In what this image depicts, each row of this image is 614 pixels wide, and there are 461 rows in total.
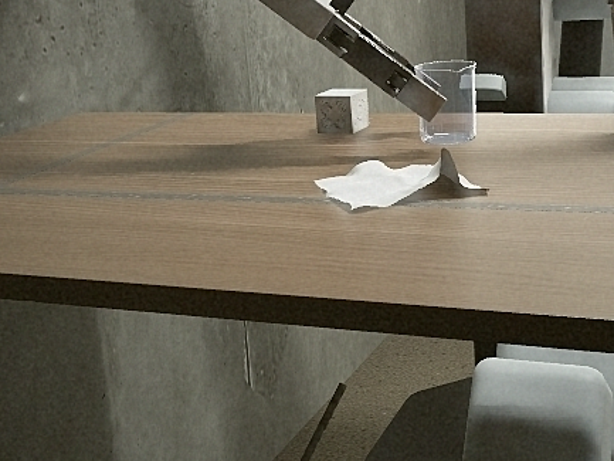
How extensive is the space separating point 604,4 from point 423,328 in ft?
3.54

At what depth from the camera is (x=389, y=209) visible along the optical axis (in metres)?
1.03

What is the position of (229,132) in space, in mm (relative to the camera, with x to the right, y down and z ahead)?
(-108, -136, 1488)

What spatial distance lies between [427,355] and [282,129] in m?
1.64

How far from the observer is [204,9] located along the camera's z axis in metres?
2.14

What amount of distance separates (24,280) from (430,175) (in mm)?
400

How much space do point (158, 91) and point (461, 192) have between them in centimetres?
104.5

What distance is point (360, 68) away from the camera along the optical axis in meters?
1.23

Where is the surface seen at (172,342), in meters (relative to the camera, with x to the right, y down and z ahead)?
(-0.259, 0.215, 2.080)

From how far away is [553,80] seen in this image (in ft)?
5.72

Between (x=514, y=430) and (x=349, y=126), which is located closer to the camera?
(x=349, y=126)

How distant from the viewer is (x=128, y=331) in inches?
76.52

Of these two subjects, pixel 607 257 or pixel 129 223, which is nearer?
pixel 607 257

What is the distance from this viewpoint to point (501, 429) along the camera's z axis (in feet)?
5.14

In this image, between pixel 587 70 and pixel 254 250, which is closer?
pixel 254 250

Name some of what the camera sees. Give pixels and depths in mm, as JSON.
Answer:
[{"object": "white tissue", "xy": [365, 178], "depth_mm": 1130}, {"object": "block", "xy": [349, 114], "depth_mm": 1397}]

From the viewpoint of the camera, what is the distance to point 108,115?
1712 mm

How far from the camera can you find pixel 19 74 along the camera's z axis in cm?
164.7
